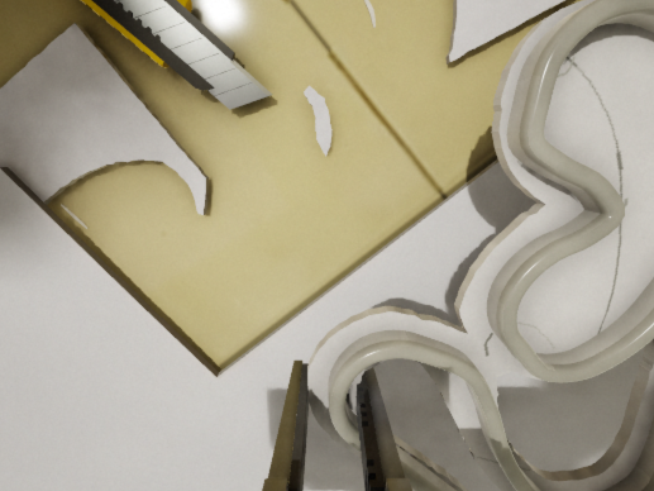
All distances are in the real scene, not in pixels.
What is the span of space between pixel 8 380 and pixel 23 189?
0.115m

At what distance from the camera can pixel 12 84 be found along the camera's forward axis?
154mm

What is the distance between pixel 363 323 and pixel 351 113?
0.103 meters

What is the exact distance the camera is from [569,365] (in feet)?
0.386

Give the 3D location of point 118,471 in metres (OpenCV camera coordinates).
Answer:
(-0.134, 0.145, 0.214)

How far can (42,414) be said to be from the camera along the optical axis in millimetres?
200

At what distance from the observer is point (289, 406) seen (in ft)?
0.372

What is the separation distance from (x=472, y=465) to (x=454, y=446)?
0.81 inches

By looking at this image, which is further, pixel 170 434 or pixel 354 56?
pixel 170 434

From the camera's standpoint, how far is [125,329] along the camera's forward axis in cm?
18.5

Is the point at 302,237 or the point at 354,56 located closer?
the point at 354,56

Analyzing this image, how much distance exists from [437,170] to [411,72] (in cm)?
4.8

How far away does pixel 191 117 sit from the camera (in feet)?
0.537

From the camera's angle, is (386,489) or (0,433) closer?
(386,489)

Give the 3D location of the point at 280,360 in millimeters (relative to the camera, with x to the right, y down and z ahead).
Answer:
(-27, 66, 192)

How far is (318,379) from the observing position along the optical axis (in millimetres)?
124

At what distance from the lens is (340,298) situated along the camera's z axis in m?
0.183
